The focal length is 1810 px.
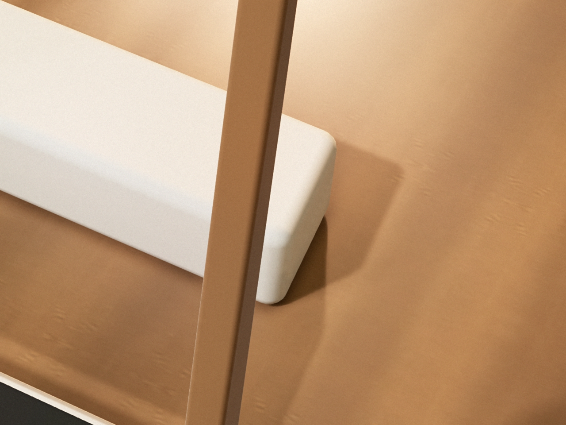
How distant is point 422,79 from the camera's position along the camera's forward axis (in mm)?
1253

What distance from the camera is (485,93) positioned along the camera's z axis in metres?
1.249

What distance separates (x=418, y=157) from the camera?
1.205m

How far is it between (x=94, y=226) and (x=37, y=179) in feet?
0.150

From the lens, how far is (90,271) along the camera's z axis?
112.3cm

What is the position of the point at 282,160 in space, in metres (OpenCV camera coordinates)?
(0.000, -0.032, 1.101)

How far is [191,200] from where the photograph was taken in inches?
42.40

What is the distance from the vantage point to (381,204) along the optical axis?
117.6 cm

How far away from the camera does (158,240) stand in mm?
1112

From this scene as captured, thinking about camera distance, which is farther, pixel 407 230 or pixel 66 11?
pixel 66 11

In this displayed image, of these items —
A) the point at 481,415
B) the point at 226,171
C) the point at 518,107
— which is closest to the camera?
the point at 226,171

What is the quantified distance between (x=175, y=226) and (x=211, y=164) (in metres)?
0.043

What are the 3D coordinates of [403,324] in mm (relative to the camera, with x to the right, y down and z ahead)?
(74, 69, 1114)

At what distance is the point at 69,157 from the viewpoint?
3.598 ft

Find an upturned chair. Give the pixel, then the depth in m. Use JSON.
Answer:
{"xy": [274, 36], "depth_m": 0.686}

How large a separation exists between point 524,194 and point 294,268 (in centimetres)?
17.9

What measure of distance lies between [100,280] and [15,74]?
5.53 inches

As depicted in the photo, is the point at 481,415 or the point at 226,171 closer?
the point at 226,171
